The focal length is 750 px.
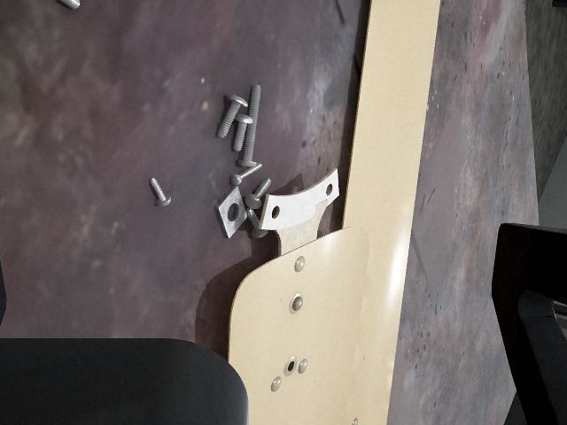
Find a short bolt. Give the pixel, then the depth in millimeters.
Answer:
(236,105), 355 millimeters

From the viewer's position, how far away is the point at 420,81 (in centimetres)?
54.2

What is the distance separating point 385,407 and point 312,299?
22.1cm

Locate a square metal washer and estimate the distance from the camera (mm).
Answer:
[232, 196], 376 mm

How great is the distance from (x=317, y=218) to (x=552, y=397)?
306 millimetres

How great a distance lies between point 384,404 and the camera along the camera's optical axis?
0.610 meters

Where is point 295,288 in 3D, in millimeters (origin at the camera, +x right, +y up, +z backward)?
(7, -42, -414)

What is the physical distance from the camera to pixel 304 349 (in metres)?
0.441

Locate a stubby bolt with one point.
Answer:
(242, 129)

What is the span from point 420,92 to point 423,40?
37mm

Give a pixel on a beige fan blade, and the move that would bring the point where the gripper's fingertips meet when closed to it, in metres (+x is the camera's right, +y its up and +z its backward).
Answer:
(311, 292), offset (0.023, -0.037, -0.294)

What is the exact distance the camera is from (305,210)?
401 mm

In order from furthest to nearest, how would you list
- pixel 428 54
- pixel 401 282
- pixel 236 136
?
pixel 401 282, pixel 428 54, pixel 236 136

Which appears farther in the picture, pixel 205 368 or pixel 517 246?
pixel 517 246

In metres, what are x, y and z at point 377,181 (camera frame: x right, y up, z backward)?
(0.065, 0.021, -0.519)

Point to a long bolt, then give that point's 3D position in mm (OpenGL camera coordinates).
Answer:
(257, 90), at (-13, 61, -372)

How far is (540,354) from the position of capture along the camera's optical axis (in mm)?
116

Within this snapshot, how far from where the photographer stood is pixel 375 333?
573 millimetres

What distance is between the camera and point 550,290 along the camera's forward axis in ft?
0.353

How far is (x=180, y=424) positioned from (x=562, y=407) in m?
0.080

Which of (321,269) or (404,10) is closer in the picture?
(321,269)

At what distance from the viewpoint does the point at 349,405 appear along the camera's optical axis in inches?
22.04
